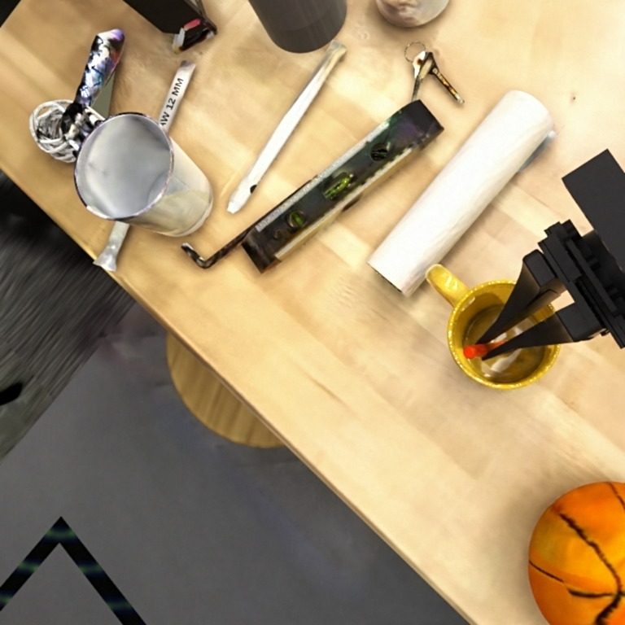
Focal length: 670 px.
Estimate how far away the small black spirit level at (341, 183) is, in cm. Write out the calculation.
Actual size ≈ 22.9 cm
Edge pixels: (250, 257), (431, 113)
Size in pixels = sqrt((431 - 250)^2 + (257 - 113)^2) = 231 px
Distance from the camera = focal length * actual size / size in pixels = 670 * 22.9 / 231 = 66.4 cm
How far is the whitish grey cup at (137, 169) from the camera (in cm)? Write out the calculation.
Actual size ≈ 13.6 cm
Edge pixels: (77, 154), (211, 188)
Size in pixels = sqrt((211 - 77)^2 + (188 - 154)^2) = 138 px
Distance from the camera = focal length * actual size / size in pixels = 670 * 13.6 / 138 = 66.0 cm
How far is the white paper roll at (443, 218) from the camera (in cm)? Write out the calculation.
Actual size ≈ 20.6 cm
Edge pixels: (390, 283), (540, 103)
Size in pixels = sqrt((540 - 390)^2 + (283 - 103)^2) = 234 px
Distance from the camera = focal length * actual size / size in pixels = 670 * 20.6 / 234 = 59.0 cm
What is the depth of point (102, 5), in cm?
80.0
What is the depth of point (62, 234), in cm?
196.7
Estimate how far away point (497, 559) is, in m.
0.60
